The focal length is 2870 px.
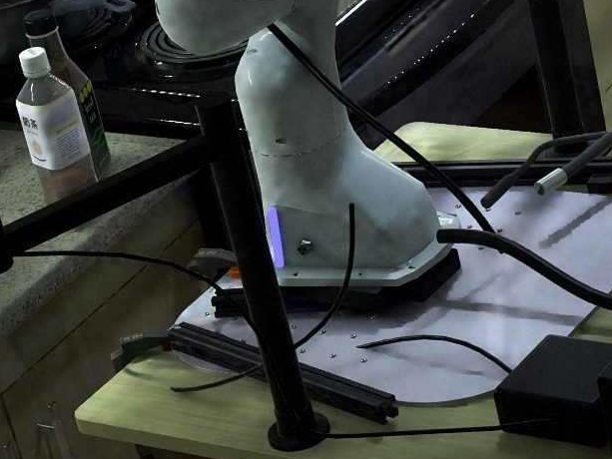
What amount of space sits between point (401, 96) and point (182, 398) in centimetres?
68.0

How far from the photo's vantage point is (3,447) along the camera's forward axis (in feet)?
10.623

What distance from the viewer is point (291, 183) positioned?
307.5 centimetres

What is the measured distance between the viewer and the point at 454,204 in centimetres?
327.3

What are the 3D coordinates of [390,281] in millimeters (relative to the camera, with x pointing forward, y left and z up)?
(3048, -90, -56)

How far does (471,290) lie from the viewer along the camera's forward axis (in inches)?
121.41

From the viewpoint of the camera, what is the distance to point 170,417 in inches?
118.10

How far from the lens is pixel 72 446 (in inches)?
133.36

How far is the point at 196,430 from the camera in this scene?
296.4 centimetres

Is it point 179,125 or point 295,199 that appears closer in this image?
point 295,199

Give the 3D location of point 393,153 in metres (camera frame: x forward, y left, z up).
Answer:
(3.440, -0.105, 0.092)

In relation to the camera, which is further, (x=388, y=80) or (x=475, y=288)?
(x=388, y=80)

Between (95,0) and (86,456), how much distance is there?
0.566m

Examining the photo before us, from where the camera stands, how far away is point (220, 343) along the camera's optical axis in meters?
3.064

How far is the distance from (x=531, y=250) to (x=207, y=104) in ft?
1.800

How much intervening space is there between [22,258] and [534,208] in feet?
1.946

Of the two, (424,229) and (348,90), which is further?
(348,90)
